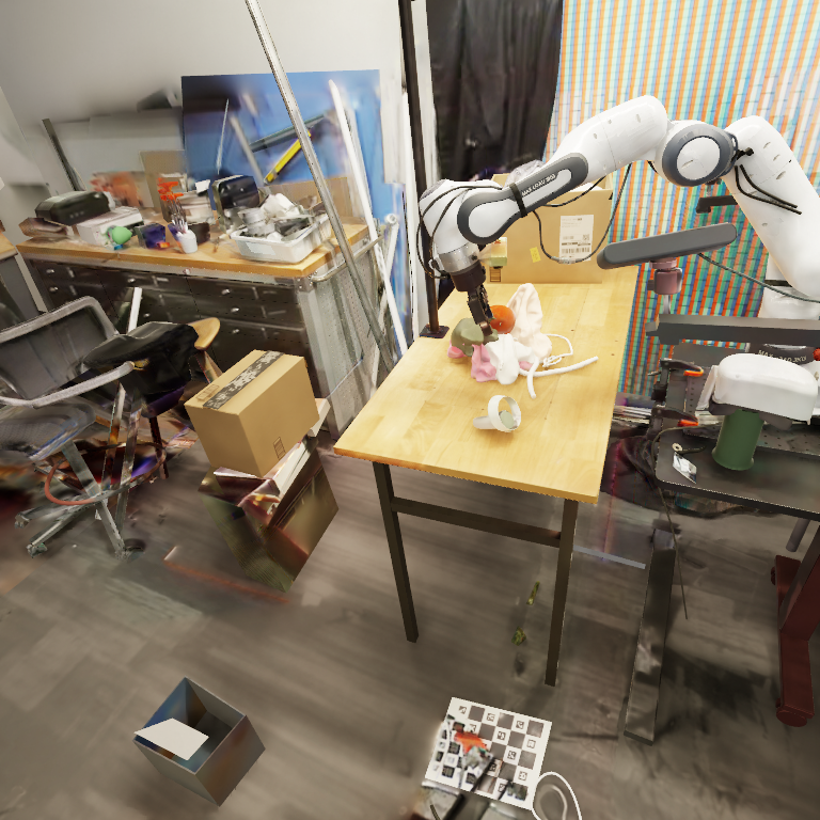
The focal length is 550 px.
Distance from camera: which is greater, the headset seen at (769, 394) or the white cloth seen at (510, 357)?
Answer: The white cloth.
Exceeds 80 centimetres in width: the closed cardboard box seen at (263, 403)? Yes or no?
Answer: No.
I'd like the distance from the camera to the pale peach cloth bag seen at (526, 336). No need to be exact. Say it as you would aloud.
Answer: One hundred forty-six centimetres.
